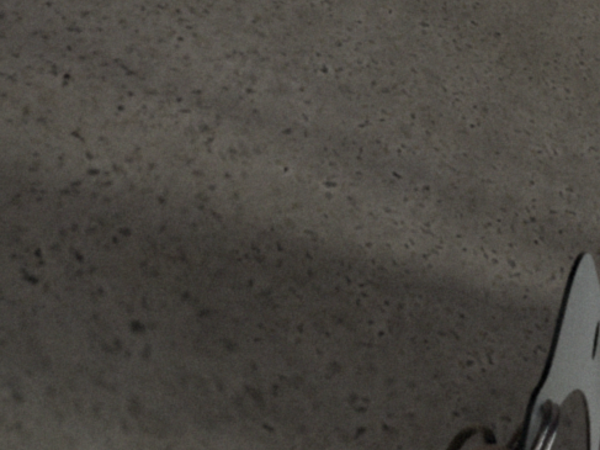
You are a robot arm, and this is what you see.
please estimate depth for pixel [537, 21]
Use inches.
Maybe 19 inches.

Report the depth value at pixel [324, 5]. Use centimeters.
Approximately 44 centimeters.

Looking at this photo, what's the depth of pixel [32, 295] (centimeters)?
The camera is 28 centimeters from pixel [32, 295].

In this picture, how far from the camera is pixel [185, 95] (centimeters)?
I'd say 36 centimeters.

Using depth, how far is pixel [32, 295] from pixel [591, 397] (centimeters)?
Somewhere around 16 centimeters.

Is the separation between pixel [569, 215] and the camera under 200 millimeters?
no

